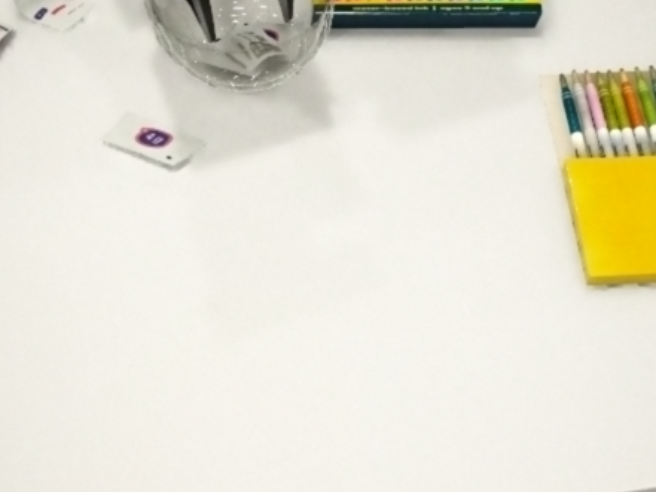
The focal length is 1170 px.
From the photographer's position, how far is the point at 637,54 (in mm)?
814

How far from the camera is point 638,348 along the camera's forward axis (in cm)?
65.4

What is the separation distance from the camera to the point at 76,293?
687mm

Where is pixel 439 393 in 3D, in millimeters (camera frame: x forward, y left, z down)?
(637, -61, 80)

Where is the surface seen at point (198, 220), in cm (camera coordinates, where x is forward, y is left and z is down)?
(72.2, 7.9, -1.5)

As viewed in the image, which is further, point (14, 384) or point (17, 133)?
point (17, 133)

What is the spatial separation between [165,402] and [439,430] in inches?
5.86

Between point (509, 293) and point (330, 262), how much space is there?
0.107 metres

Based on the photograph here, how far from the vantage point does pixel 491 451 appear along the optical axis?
61.3 cm

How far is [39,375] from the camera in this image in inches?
25.62

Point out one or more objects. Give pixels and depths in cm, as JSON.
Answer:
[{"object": "green pencil", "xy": [644, 97], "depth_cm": 77.5}, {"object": "small packet", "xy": [174, 149], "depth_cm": 75.6}, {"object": "pink pencil", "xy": [603, 130], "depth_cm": 75.6}]

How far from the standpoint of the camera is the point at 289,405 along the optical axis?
63.5cm

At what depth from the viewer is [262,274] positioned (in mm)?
694

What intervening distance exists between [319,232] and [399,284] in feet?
0.205

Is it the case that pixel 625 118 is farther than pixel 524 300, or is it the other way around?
pixel 625 118

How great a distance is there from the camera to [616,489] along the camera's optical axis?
59.7 centimetres

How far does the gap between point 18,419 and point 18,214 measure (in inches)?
5.86

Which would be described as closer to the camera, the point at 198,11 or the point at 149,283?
the point at 149,283
